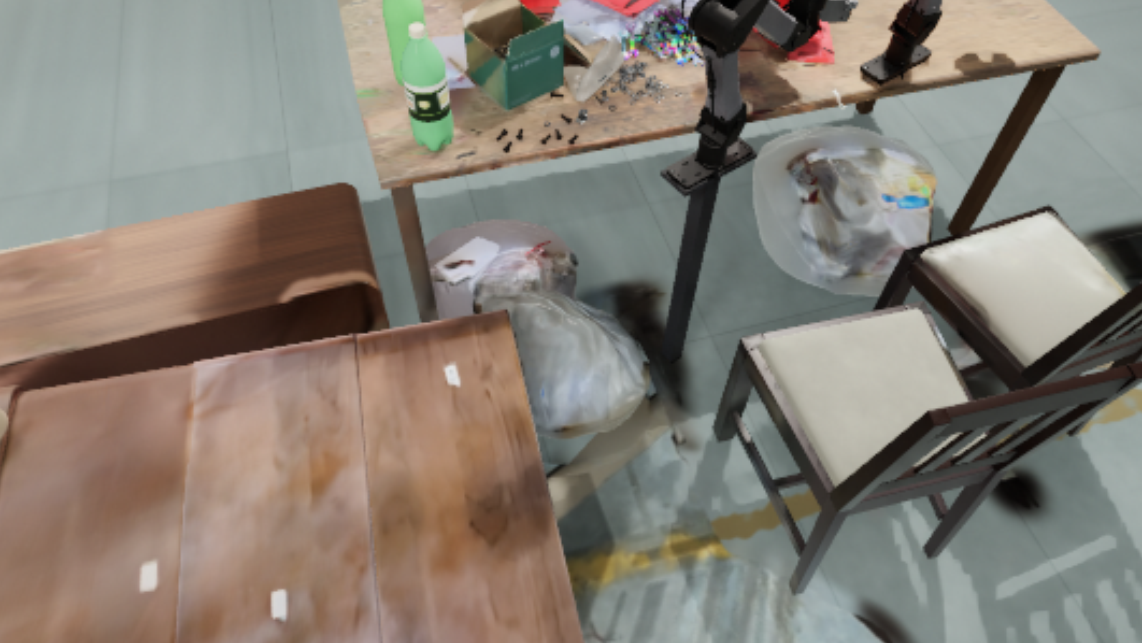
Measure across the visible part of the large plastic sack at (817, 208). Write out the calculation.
Real size ≈ 52.0 cm
Edges: (755, 204), (931, 216)
Size in the image = √((931 - 755)² + (216 - 204)²) = 176 px
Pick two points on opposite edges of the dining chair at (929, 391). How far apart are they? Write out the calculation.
Real size ≈ 51.2 cm
Edges: (906, 303), (964, 524)
Size in the image = √((964 - 906)² + (524 - 303)²) = 228 px
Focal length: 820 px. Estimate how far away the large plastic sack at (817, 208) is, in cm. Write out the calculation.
Depth = focal length × real size / size in the image = 820 × 52.0 / 176 = 242.3 cm
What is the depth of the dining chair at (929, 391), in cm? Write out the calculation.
Depth = focal length × real size / size in the image = 820 × 51.2 / 228 = 184.1 cm
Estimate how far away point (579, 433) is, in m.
2.083
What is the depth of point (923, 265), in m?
2.030
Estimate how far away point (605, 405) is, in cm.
207.7
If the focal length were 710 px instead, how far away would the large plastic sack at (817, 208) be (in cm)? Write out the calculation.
Depth = focal length × real size / size in the image = 710 × 52.0 / 176 = 209.8 cm
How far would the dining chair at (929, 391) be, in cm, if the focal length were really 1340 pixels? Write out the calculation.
Depth = focal length × real size / size in the image = 1340 × 51.2 / 228 = 300.9 cm
